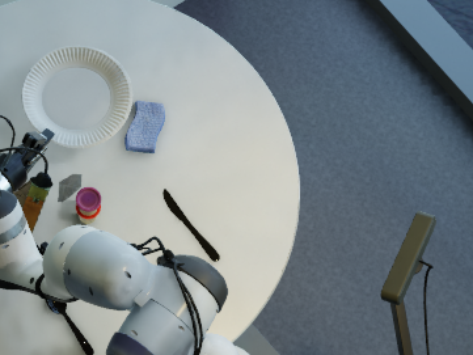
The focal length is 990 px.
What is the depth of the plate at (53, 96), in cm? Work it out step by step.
Actual size: about 22.5 cm
Opposite edges: (20, 96), (132, 96)
Apparent size = 132 - 20 = 112 px
Distance from the camera = focal length * actual size / apparent size = 990 * 22.5 / 112 = 198.9 cm
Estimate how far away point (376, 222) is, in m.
3.29
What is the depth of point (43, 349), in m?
1.94
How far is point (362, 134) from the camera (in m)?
3.42
